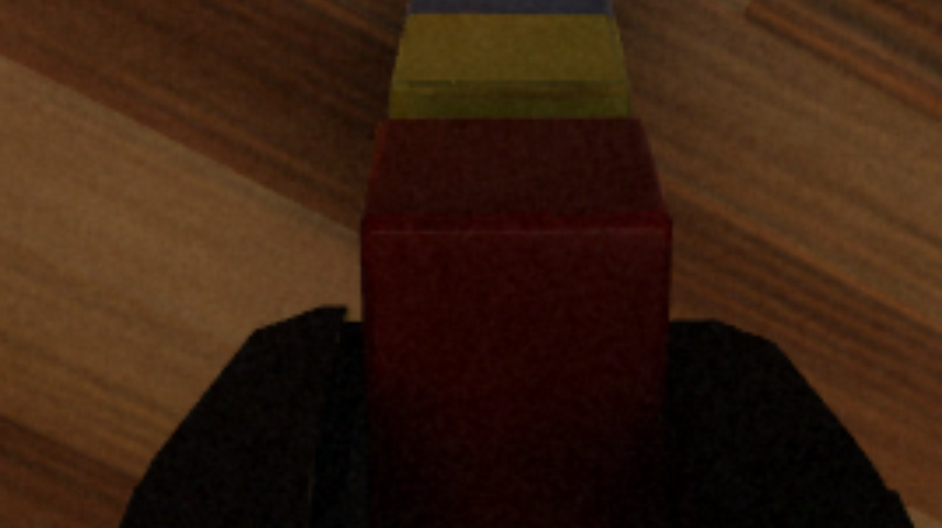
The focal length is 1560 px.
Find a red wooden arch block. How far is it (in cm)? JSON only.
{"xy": [495, 291], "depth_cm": 14.8}
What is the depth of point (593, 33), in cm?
19.7
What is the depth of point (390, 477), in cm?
15.4
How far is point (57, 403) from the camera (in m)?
0.261
